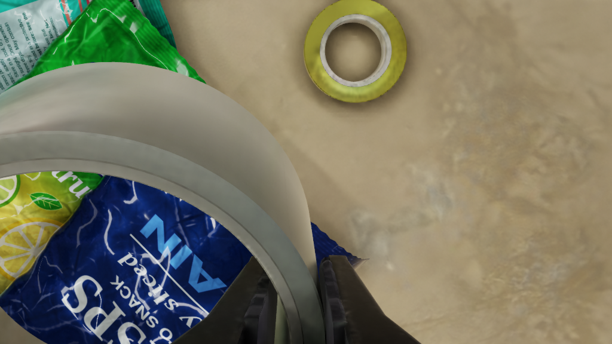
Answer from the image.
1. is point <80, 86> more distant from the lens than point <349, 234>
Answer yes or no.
no
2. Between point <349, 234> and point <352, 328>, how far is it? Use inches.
9.8 in
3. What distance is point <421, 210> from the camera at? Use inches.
13.7 in
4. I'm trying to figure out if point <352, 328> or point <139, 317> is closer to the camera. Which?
point <352, 328>
